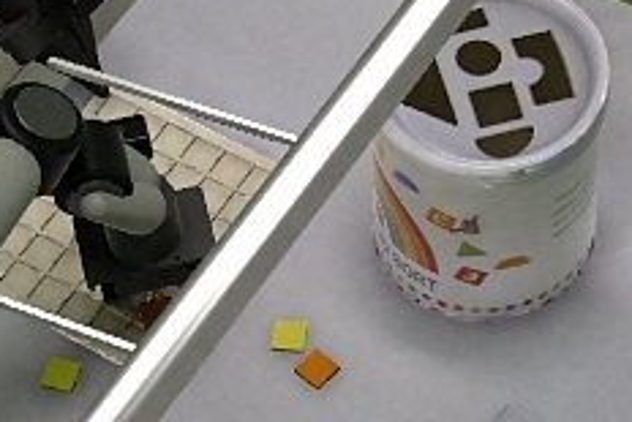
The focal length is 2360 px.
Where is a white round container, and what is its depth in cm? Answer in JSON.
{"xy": [527, 270], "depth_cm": 181.1}
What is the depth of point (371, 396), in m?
1.84
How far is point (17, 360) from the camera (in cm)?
187.4
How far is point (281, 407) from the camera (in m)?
1.84
